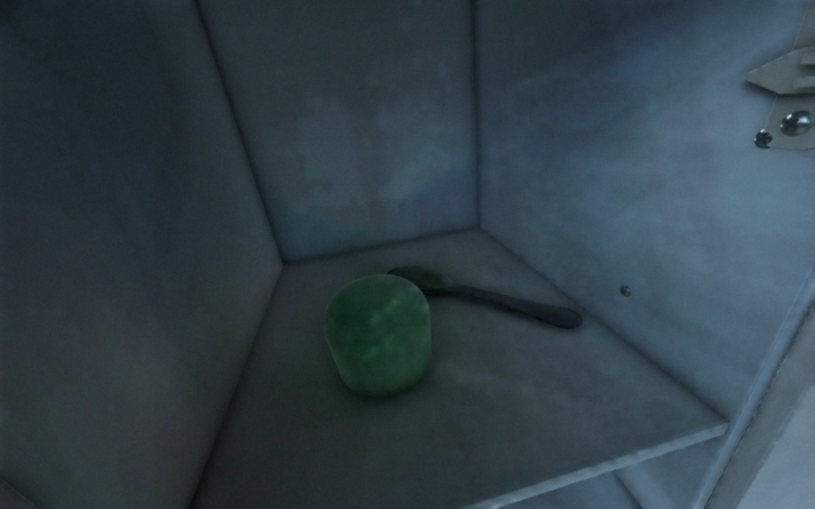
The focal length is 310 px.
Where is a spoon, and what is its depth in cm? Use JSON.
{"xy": [427, 281], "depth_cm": 26.8}
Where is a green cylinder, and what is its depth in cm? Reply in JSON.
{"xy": [382, 335], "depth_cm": 15.2}
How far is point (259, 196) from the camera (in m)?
0.310
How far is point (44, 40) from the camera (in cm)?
10.7
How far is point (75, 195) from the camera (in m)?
0.107
